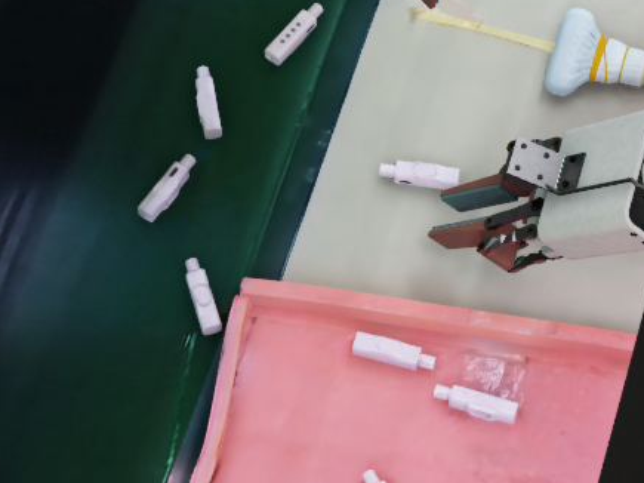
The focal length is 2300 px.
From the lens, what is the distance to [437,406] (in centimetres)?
154.7

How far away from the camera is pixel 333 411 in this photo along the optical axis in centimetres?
154.8

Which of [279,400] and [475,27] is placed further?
[475,27]

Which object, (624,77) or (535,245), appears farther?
(624,77)

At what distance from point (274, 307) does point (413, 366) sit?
0.352 feet

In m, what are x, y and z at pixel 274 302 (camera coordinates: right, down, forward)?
(-0.032, 0.042, 1.580)

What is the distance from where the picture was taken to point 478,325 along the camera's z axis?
155.7 cm

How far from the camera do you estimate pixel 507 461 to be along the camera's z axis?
1.527 meters

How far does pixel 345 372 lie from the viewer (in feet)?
5.121

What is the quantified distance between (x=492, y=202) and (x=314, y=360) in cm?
16.2

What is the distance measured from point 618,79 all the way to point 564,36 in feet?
0.165

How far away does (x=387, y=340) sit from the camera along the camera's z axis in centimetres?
155.6

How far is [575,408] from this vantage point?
154.4cm

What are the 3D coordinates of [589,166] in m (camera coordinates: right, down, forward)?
(0.170, -0.047, 1.460)

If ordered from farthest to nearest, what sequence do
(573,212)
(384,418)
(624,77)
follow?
(624,77), (384,418), (573,212)

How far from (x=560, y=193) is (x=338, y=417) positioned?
0.220 metres

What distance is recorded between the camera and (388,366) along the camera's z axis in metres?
1.562
